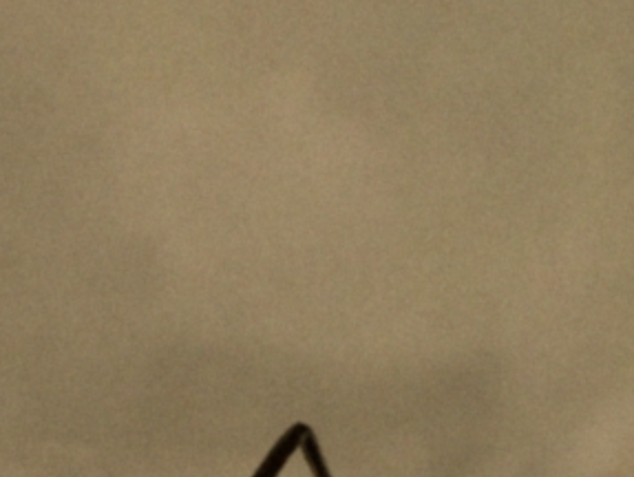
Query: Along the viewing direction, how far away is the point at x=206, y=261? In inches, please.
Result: Estimated at 14.2 inches.
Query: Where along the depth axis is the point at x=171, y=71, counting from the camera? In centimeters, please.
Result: The camera is 31.5 centimeters from the point at x=171, y=71.
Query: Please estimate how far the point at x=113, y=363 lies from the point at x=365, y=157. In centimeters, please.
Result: I get 25.2 centimeters.
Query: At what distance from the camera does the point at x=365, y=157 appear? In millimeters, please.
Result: Maybe 357 millimeters.
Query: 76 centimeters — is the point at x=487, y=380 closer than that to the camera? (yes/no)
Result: Yes
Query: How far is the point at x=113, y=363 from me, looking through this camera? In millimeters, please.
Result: About 375 millimeters.
